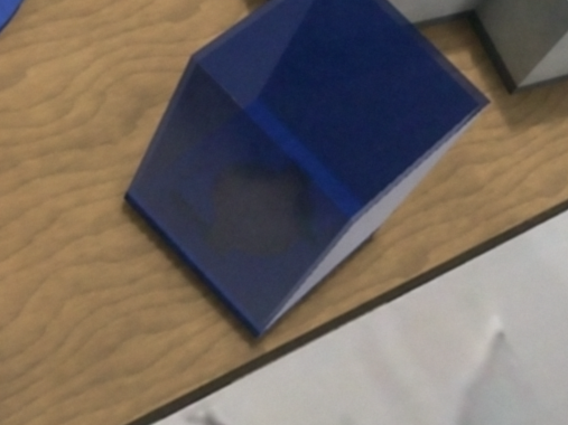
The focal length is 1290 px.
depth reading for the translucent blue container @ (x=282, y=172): 12.1 inches
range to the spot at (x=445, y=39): 17.3 inches
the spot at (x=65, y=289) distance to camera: 14.0 inches
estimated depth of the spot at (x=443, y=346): 15.2 inches
